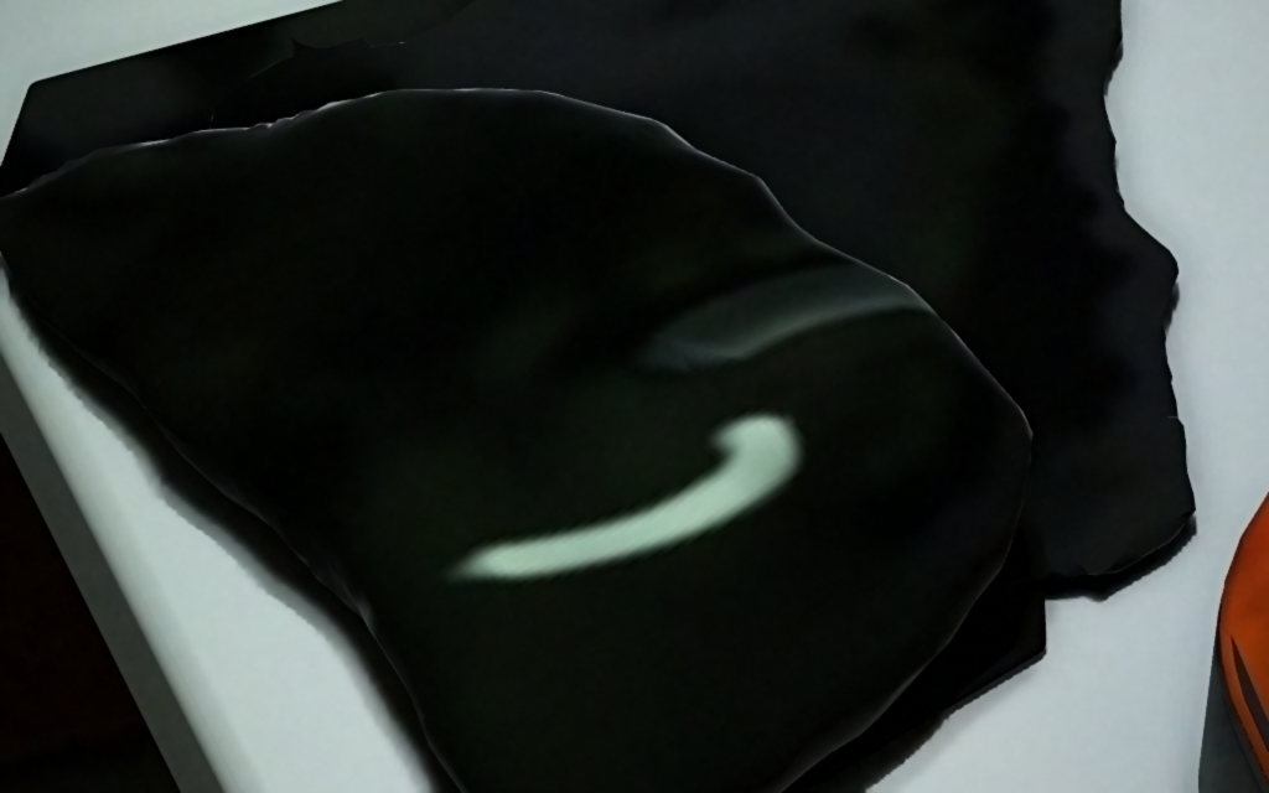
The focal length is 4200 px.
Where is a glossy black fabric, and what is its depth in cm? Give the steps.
Pixel: (739, 525)
Edges: (312, 571), (757, 176)
Apparent size = √((757 - 312)² + (571 - 176)²) = 595 px
True size ≈ 7.2 cm
Distance = focal length · true size / apparent size = 4200 · 7.2 / 595 = 50.8 cm
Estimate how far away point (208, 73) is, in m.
0.563
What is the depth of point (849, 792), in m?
0.502
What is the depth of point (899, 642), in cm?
49.0
